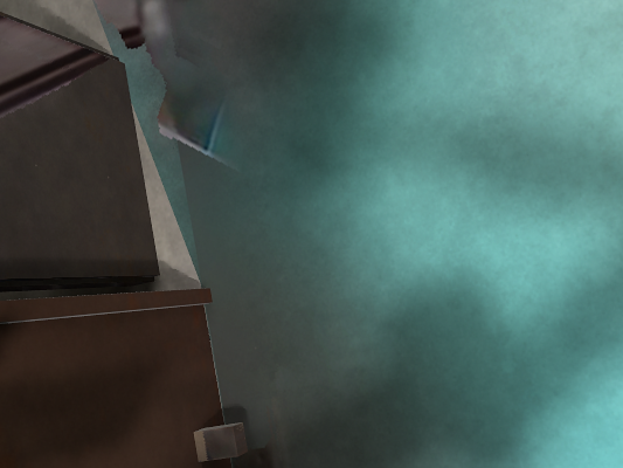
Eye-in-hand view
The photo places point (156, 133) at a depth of fifty-one inches.
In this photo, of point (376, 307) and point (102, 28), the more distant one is point (102, 28).
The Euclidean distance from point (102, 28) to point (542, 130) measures twenty-seven inches.
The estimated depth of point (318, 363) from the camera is forty-seven inches.
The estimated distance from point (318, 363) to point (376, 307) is five inches.
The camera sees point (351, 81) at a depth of forty-seven inches.
